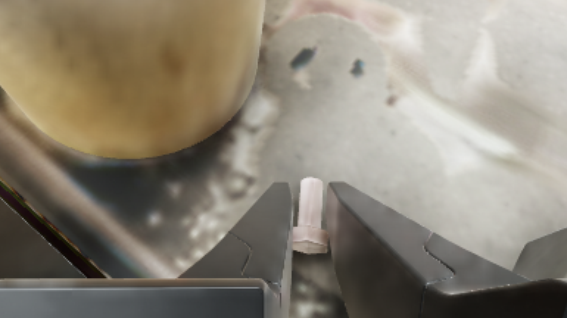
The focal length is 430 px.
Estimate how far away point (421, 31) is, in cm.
14.6
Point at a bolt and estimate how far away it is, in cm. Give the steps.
Position in the image: (310, 192)
Edges: (310, 178), (310, 252)
Size in pixels = 252 - 178 = 74 px
Real size: about 1.9 cm
Distance = focal length * real size / size in pixels = 430 * 1.9 / 74 = 11.0 cm
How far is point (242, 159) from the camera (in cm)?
12.3
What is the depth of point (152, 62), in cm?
8.4
